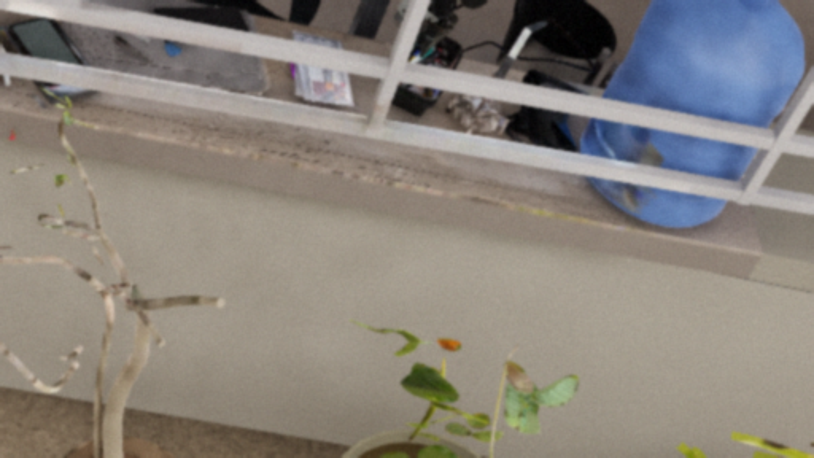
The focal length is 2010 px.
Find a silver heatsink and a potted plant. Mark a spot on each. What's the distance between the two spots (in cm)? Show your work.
Silver heatsink: at (468, 102), depth ≈ 358.0 cm
Potted plant: at (131, 368), depth ≈ 335.8 cm
Offset in the image plane ≈ 72.9 cm
Depth offset = 358.0 − 335.8 = 22.2 cm
Straight-line distance = √(offset in the image plane² + depth offset²) = √(72.9² + 22.2²) = 76.2 cm
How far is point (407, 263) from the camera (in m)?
3.60
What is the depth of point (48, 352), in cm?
371.0
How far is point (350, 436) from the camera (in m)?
3.93
